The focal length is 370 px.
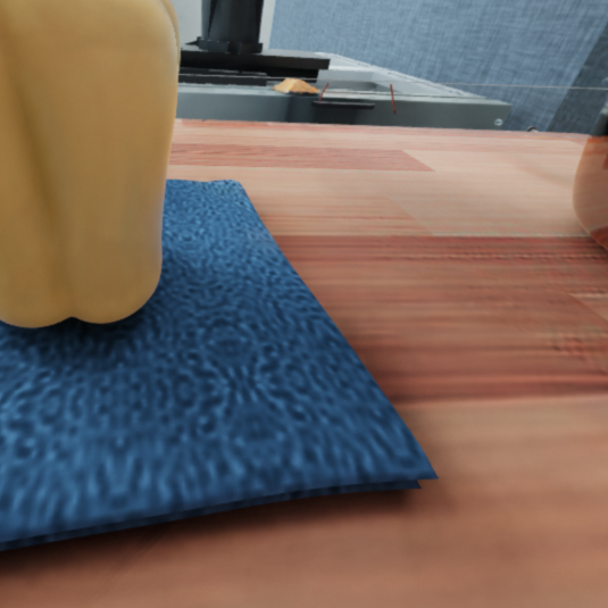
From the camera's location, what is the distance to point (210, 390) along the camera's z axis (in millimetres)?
62

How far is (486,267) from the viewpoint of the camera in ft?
0.43

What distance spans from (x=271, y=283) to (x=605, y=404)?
6.8 centimetres

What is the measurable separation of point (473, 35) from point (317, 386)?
1.853 feet

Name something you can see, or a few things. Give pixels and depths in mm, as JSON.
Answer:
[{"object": "yellow vegetable", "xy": [81, 101], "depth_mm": 35}]

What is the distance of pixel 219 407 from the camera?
60 mm

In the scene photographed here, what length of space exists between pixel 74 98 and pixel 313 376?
0.06 m

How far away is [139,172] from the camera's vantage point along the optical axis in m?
0.05

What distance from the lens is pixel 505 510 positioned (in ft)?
0.24

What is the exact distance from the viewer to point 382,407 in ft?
0.23

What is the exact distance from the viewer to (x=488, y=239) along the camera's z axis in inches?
5.81

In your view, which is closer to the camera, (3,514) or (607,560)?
(3,514)

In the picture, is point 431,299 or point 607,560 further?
point 431,299

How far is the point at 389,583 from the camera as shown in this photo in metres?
0.06

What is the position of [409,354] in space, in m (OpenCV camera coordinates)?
(0.019, 0.008, 0.093)

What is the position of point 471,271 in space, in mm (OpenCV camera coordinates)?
(43, -13, 128)

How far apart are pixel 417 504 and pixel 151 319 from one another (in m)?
0.05

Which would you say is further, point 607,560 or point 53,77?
point 607,560
